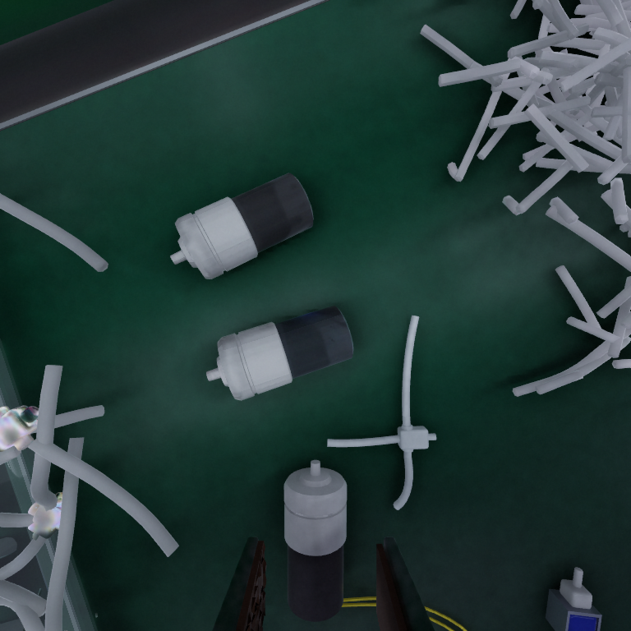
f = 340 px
> After a 2.1 centimeters push forward along its pointing axis, is the end effector still shy of the white tube connector seen at column 418, row 438?
A: No
B: Yes
B: Yes
> Do I correct left or right to get aligned with the white tube connector seen at column 418, row 438?
A: left
B: right
B: right
> Tell me the end-effector-frame translation to the white-capped cylinder seen at column 246, row 366.
A: right by 2.8 centimeters / up by 7.2 centimeters / forward by 1.0 centimeters
B: left by 2.8 centimeters / up by 7.2 centimeters / forward by 1.0 centimeters
C: left by 2.8 centimeters / down by 7.2 centimeters / forward by 1.0 centimeters
D: right by 2.8 centimeters / down by 7.2 centimeters / forward by 1.0 centimeters
B: left by 2.8 centimeters / up by 7.2 centimeters / forward by 1.0 centimeters
> How big is the gap between the gripper tips and the spot at pixel column 569, row 587?
A: 3.9 centimeters
B: 12.2 centimeters
C: 21.5 centimeters
D: 6.9 centimeters
B: 12.2 centimeters
> Ignoring left-right and up-down, how far ahead of the fingers along the gripper's axis is the spot at pixel column 561, row 607?
A: 1.0 centimeters
B: 1.8 centimeters
C: 0.6 centimeters
D: 3.2 centimeters
D: 3.2 centimeters
> You're trying to reach the spot at pixel column 561, row 607. Move left or right?
A: left
B: right
B: right
